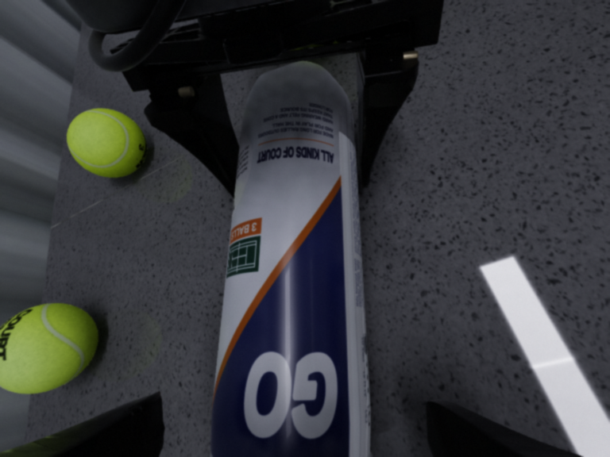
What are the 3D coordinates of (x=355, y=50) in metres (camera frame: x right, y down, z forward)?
(0.023, -0.081, 0.133)

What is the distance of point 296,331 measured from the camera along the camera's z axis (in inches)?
4.61

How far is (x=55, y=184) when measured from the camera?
1.279 feet

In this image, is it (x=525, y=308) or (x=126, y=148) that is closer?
(x=525, y=308)

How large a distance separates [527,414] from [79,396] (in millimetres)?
322

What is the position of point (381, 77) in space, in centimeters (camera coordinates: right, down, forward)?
(3.1, -6.1, 11.7)

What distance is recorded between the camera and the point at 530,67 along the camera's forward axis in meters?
0.185

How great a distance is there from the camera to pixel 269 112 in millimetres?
158

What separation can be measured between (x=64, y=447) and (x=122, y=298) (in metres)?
0.232

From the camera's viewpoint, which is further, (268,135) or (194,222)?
(194,222)

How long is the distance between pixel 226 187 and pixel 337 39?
10.1 cm

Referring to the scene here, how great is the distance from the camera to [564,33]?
18.4cm

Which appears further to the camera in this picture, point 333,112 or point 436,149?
point 436,149

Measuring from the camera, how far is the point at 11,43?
0.419 meters

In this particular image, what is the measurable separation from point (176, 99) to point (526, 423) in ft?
0.739

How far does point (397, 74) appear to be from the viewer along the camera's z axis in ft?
0.382

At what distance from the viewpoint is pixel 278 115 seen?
0.510 ft
